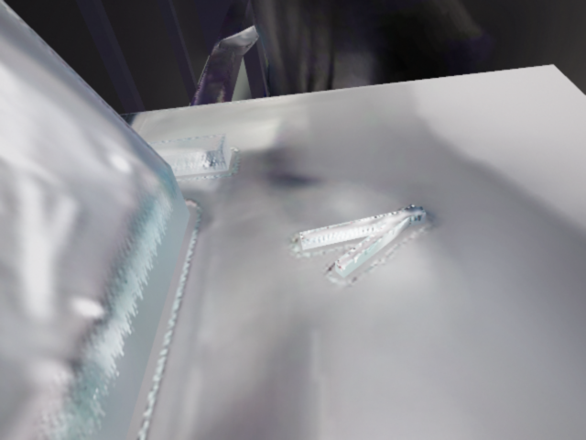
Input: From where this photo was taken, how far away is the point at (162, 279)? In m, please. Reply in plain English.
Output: It's 0.174 metres away.
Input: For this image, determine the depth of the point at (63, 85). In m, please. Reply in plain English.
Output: 0.155 metres, roughly.
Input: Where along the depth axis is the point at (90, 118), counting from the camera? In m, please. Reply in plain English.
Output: Looks like 0.160 metres.
